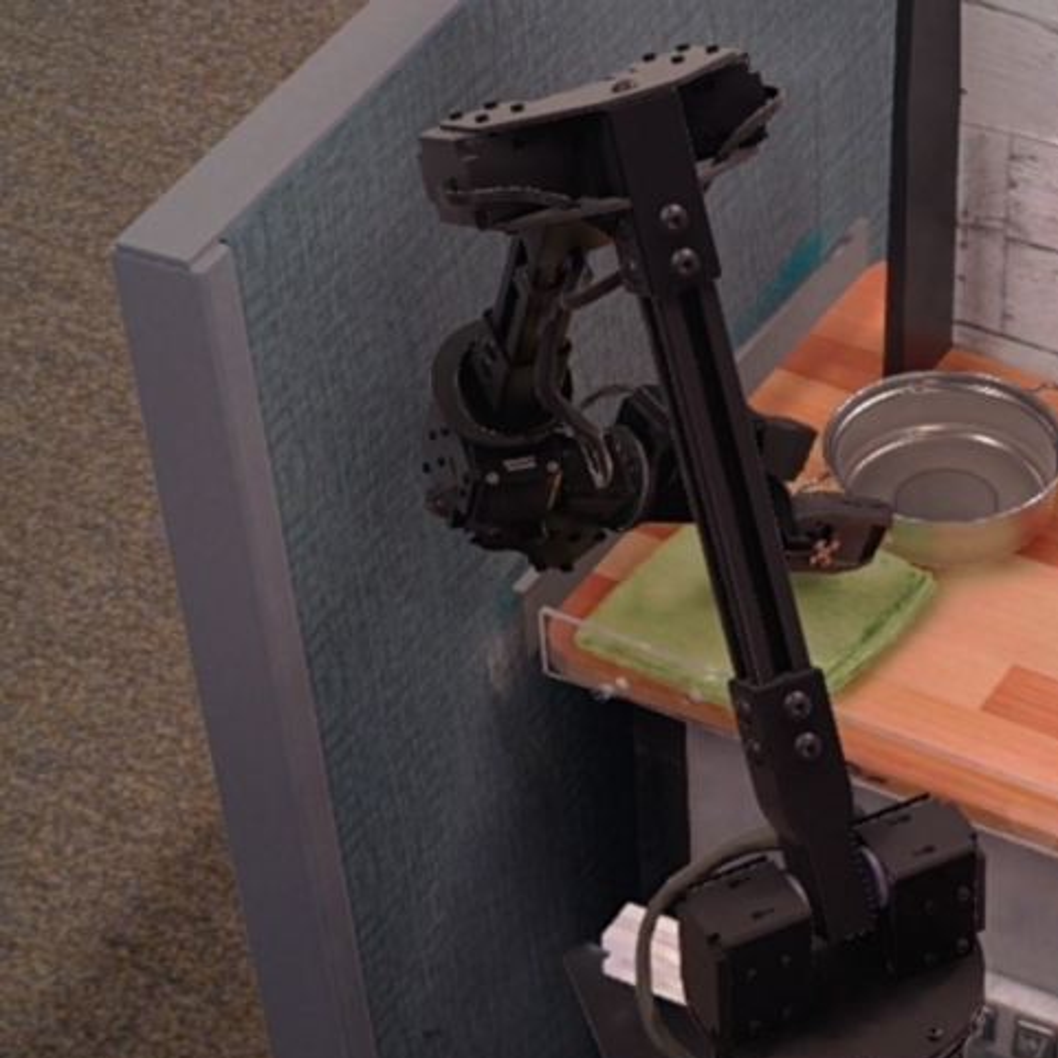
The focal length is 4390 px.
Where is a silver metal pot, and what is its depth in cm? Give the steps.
Position in the image: (986, 432)
Edges: (837, 409), (1053, 503)
Size in the image = √((1053 - 837)² + (503 - 409)²) = 236 px
True size ≈ 9.8 cm
Distance = focal length × true size / size in the image = 4390 × 9.8 / 236 = 182.3 cm
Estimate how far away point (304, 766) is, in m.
1.633
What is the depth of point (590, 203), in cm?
134.5
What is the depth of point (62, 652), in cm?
250.2
